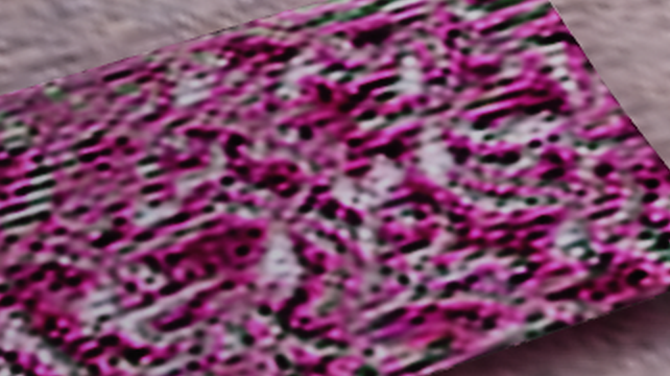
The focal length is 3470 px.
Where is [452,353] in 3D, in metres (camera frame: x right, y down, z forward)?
(0.011, 0.016, 0.336)

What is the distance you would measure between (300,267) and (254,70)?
30mm

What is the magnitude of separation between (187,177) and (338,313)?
0.026 m

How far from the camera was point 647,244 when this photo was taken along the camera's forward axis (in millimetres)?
345

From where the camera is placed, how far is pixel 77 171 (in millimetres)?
359

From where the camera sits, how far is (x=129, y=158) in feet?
1.180

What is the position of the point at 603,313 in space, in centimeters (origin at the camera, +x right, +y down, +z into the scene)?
(2.6, 1.2, 33.8)

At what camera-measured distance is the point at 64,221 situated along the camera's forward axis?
0.354 metres

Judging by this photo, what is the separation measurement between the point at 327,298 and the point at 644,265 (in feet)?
0.103

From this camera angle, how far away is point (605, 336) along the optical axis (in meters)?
0.345

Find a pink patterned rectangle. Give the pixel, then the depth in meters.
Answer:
[212, 281], 0.347 meters

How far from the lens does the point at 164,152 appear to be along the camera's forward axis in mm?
360

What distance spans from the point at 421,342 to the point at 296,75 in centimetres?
4.2

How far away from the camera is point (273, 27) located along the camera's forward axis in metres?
0.374

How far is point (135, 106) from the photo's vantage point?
365 millimetres
